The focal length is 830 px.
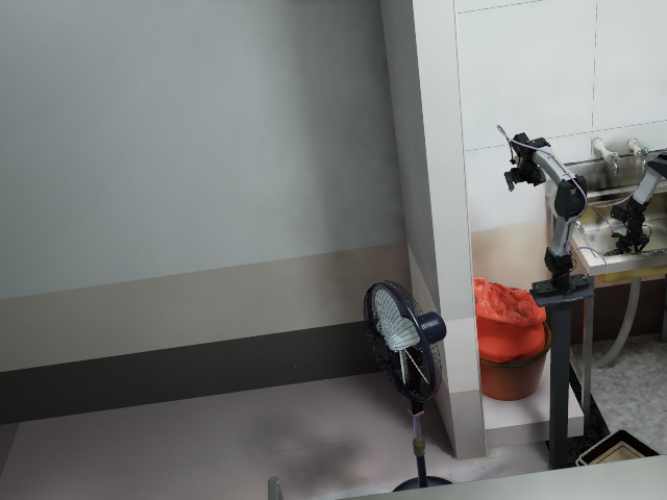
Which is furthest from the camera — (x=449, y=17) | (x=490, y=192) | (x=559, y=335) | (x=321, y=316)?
(x=321, y=316)

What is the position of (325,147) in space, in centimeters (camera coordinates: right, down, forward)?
(-3.3, -43.7, 351.3)

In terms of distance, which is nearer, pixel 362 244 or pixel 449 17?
pixel 449 17

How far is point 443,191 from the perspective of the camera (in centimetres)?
290.2

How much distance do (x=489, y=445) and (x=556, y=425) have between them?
1.305 ft

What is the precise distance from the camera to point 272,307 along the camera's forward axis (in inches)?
155.14

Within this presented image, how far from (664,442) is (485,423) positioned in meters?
0.769

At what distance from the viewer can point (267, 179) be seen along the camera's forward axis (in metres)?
3.577

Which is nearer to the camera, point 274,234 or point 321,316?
point 274,234

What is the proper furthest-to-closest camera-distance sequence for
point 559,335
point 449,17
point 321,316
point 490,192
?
point 321,316 → point 490,192 → point 559,335 → point 449,17

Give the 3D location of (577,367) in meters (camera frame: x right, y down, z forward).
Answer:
(1.094, 0.525, 3.695)

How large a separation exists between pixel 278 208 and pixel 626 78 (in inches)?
61.82

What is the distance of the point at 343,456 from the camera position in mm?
3740

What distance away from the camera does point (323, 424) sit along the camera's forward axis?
392.9 centimetres

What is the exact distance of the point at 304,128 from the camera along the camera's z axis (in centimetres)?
346.1

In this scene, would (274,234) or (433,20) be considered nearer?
(433,20)

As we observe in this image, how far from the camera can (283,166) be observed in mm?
3548

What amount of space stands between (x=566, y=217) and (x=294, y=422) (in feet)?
5.883

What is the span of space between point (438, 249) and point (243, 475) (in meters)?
1.464

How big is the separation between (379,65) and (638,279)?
4.709 feet

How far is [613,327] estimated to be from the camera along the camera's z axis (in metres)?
4.130

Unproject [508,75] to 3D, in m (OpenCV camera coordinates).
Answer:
(0.717, -0.717, 3.390)

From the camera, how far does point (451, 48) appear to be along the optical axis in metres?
2.626
